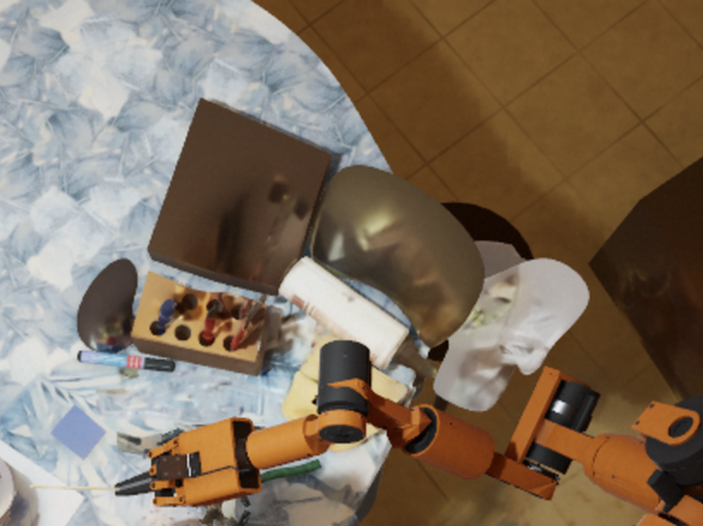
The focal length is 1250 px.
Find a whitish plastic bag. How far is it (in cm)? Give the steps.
Location: (537, 303)
Endpoints: (492, 405), (535, 259)
Span in pixels = √((535 − 492)² + (405 − 259)²) = 152 px
Actual span ≈ 24.0 cm
Distance from the camera = focal length × actual span ÷ span in pixels = 1250 × 24.0 ÷ 152 = 197.4 cm
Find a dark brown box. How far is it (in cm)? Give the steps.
Location: (246, 172)
Endpoints: (214, 281), (268, 127)
Span in pixels = √((268 − 214)² + (281 − 127)²) = 163 px
Actual span ≈ 23.4 cm
Distance from the camera = focal length × actual span ÷ span in pixels = 1250 × 23.4 ÷ 163 = 179.4 cm
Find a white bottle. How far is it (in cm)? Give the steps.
Location: (299, 289)
Endpoints: (288, 273), (434, 378)
Span in pixels = √((434 − 288)² + (378 − 273)²) = 180 px
Actual span ≈ 24.7 cm
Distance from the camera = focal length × actual span ÷ span in pixels = 1250 × 24.7 ÷ 180 = 171.5 cm
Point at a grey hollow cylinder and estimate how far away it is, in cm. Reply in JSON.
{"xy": [0, 490], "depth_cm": 175.2}
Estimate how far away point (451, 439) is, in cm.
134.9
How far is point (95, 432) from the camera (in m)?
1.763
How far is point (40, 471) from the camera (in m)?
1.759
